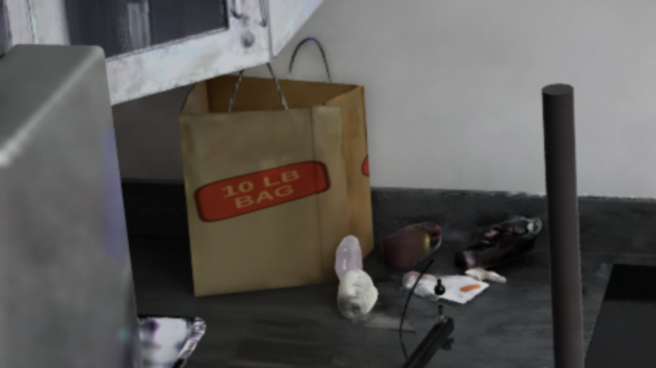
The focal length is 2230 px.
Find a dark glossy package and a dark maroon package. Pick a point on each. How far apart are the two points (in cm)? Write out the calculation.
Dark glossy package: pixel (490, 243), depth ≈ 367.7 cm
Dark maroon package: pixel (405, 252), depth ≈ 368.5 cm
Offset in the image plane ≈ 14.0 cm
Depth offset = 368.5 − 367.7 = 0.8 cm
Distance = √(offset in the image plane² + depth offset²) = √(14.0² + 0.8²) = 14.0 cm
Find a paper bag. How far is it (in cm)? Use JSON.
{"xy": [300, 206], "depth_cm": 361.3}
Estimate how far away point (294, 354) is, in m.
3.456
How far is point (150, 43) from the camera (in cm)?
318.6
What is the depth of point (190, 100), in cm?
362.1
